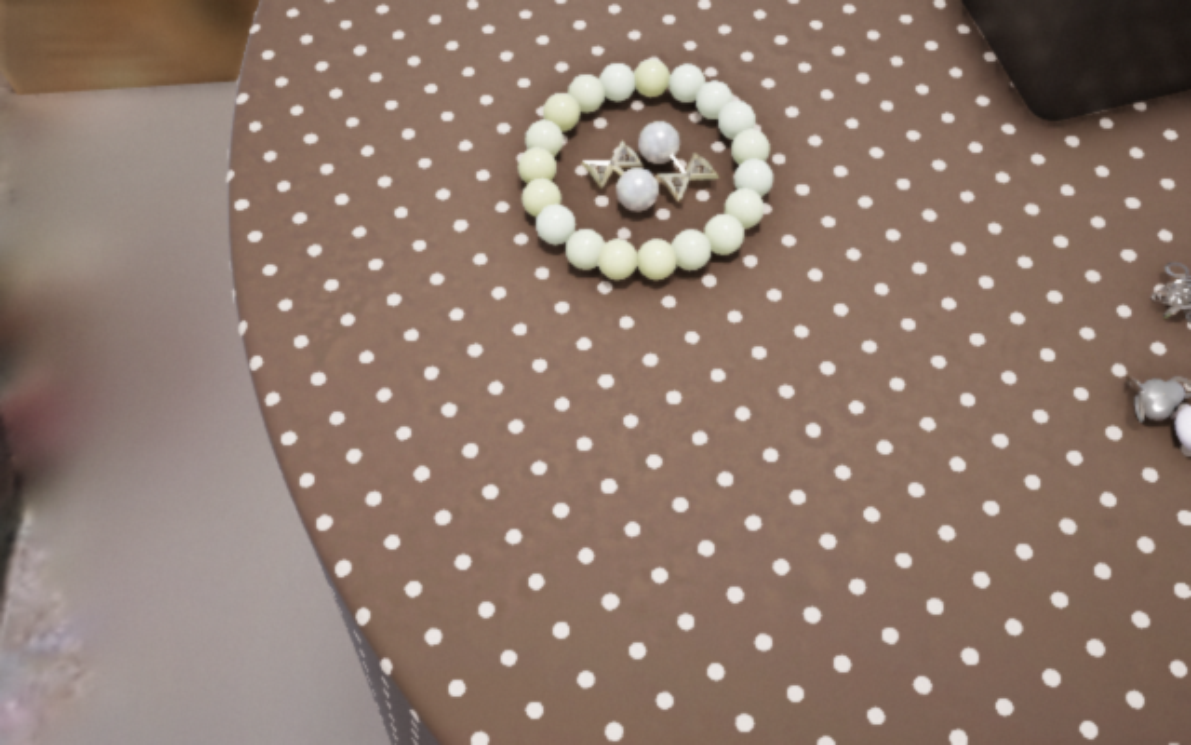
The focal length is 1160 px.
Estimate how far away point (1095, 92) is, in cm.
31.1
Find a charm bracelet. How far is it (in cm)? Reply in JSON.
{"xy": [1177, 300], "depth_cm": 28.2}
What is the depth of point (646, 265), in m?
0.290
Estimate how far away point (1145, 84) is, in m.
0.314
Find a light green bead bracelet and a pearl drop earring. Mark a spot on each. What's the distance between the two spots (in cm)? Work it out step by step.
Light green bead bracelet: at (587, 86), depth ≈ 31.8 cm
Pearl drop earring: at (650, 142), depth ≈ 30.8 cm
Gap across the image ≈ 2.4 cm
Depth gap = 31.8 − 30.8 = 1.0 cm
Total distance = √(gap across the image² + depth gap²) = √(2.4² + 1.0²) = 2.6 cm
